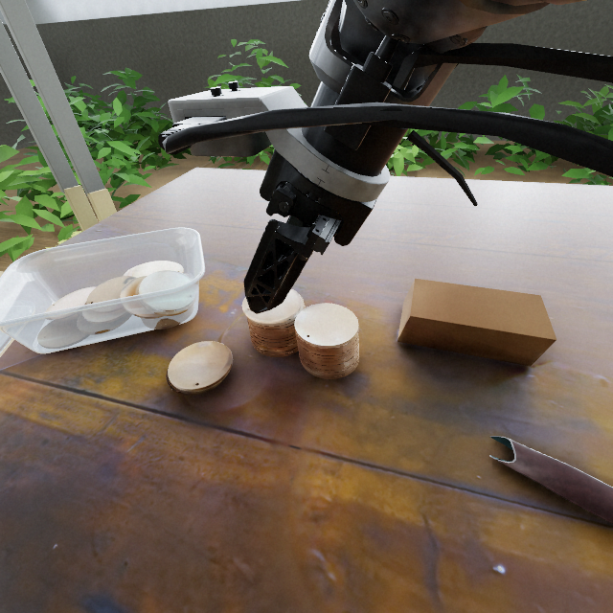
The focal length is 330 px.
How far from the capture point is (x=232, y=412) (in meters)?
0.234

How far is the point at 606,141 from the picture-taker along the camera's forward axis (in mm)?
74

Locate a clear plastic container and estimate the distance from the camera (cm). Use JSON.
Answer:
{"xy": [26, 307], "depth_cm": 30.2}

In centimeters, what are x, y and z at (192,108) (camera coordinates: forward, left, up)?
(16.9, 5.8, 10.1)

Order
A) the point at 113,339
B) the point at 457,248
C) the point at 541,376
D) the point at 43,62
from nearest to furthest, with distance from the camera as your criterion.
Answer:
the point at 541,376 < the point at 113,339 < the point at 457,248 < the point at 43,62

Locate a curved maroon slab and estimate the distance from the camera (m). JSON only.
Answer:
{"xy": [597, 493], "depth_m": 0.174}

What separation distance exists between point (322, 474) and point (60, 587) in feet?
0.457

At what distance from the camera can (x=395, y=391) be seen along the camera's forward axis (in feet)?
0.792

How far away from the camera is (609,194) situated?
1.646ft

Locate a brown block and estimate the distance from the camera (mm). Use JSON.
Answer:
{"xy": [505, 318], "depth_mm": 252}

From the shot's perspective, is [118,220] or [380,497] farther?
[118,220]

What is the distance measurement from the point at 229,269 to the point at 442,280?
23.6cm

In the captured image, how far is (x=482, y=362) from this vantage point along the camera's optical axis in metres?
0.259

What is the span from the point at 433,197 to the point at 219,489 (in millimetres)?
502

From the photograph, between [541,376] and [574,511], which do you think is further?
[541,376]

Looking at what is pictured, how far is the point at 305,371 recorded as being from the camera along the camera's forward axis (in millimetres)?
260

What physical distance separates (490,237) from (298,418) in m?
0.345

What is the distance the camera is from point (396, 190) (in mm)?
558

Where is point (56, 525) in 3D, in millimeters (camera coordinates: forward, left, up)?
(182, 138, -121)

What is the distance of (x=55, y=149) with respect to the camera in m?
1.374
